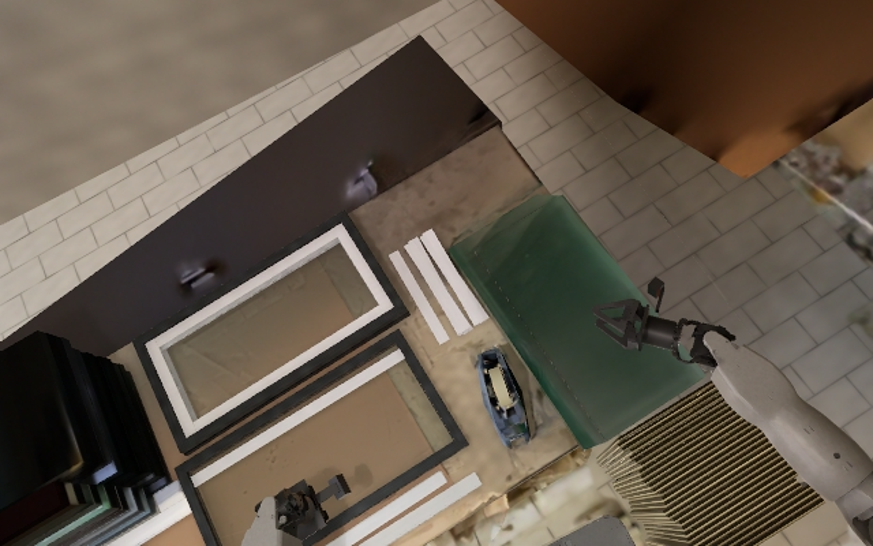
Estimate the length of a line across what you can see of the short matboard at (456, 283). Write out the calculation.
Physical size ≈ 27.4 cm
Endpoints: (424, 233), (482, 322)
Apparent size = sqrt((482 - 424)^2 + (322 - 233)^2) = 106 px
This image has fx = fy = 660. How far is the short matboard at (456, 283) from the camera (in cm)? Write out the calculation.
Depth = focal length * physical size / apparent size = 660 * 27.4 / 106 = 170.6 cm
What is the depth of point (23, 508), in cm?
121.5
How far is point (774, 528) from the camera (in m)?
1.58
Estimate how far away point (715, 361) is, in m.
1.23
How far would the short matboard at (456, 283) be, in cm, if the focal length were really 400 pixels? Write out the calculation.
Depth = focal length * physical size / apparent size = 400 * 27.4 / 106 = 103.4 cm
